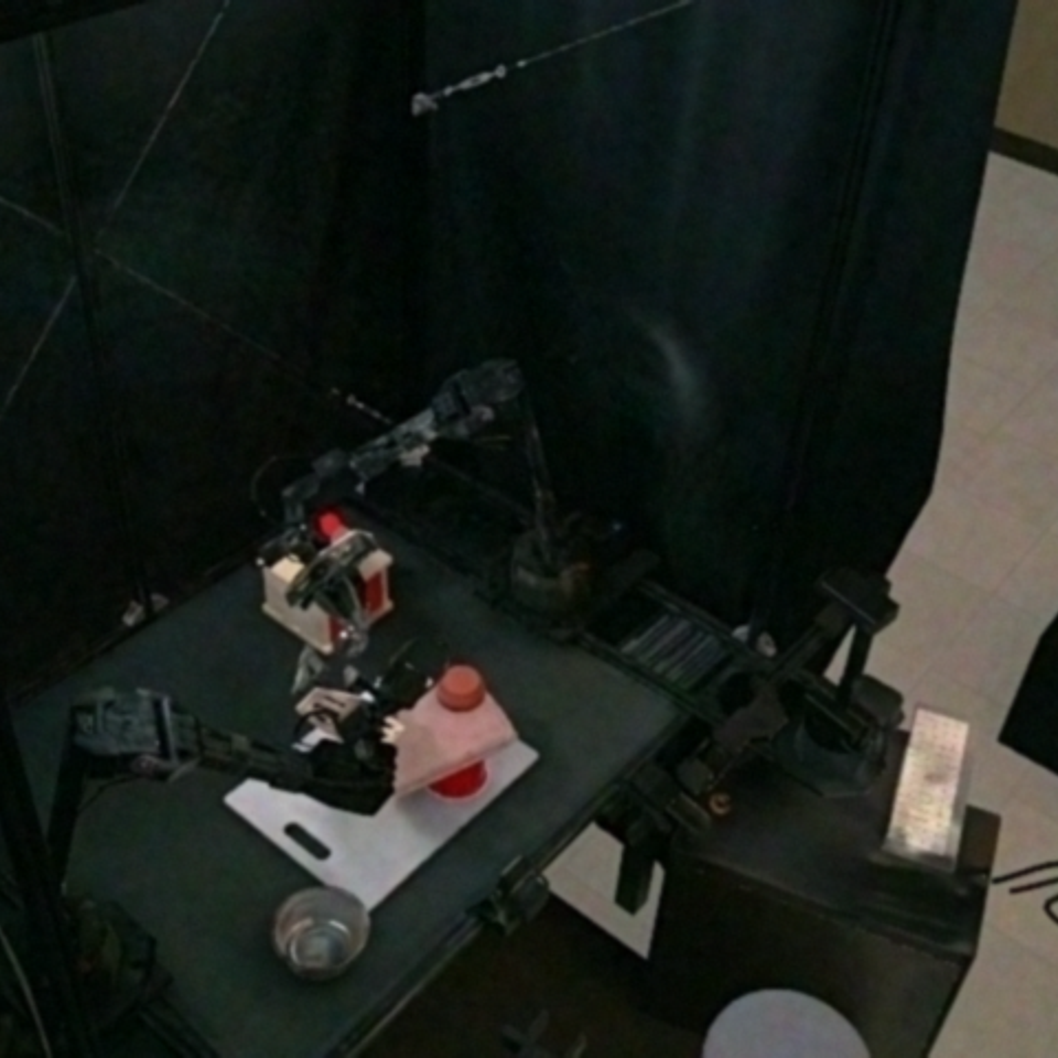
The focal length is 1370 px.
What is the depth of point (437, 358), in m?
2.369
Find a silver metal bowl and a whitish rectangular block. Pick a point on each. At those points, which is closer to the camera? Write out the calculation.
Silver metal bowl: at (314, 913), depth ≈ 176.2 cm
Whitish rectangular block: at (946, 741), depth ≈ 240.9 cm
Compare the depths: 176.2 < 240.9
Closer to the camera: silver metal bowl
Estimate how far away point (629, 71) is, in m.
1.840
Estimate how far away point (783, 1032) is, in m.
2.021
